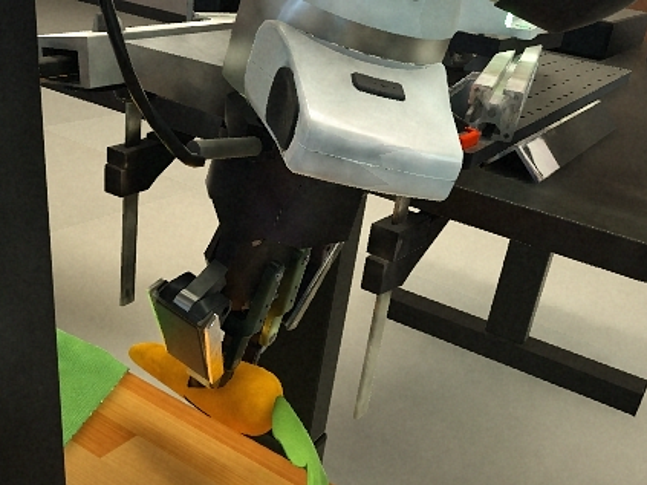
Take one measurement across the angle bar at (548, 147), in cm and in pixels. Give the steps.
True size ~ 3.3 cm
Edges: (539, 131), (560, 168)
Size in the image = sqrt((560 - 539)**2 + (168 - 131)**2) = 43 px
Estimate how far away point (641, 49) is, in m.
1.366
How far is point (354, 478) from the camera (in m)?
1.339
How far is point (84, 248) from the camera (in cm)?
201.9
